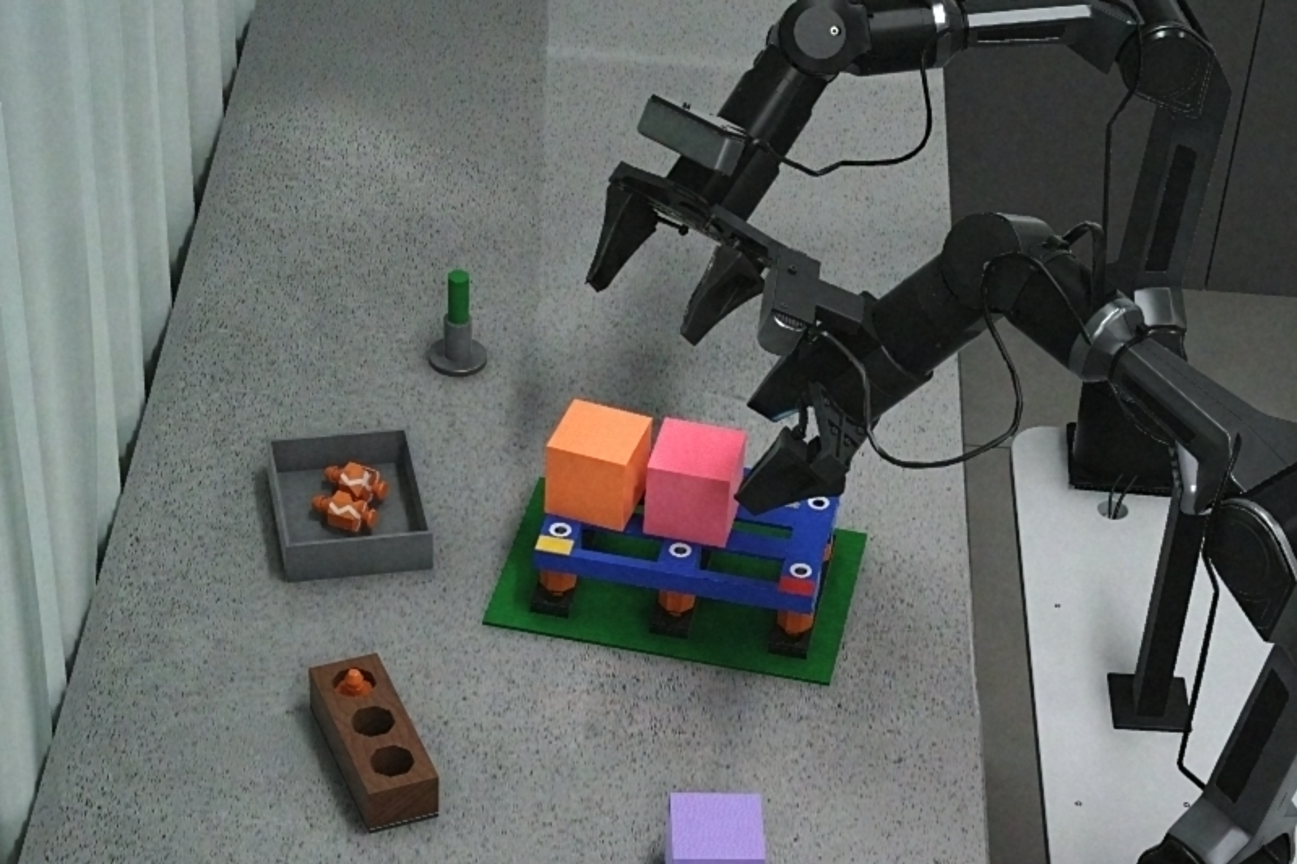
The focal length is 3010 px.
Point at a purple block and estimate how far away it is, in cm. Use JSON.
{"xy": [731, 843], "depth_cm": 190.5}
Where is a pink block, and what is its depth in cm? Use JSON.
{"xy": [680, 491], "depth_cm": 209.2}
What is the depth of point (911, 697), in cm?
211.1
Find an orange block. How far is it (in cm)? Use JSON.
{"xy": [616, 449], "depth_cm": 209.5}
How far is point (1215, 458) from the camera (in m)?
1.771
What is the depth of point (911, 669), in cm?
213.3
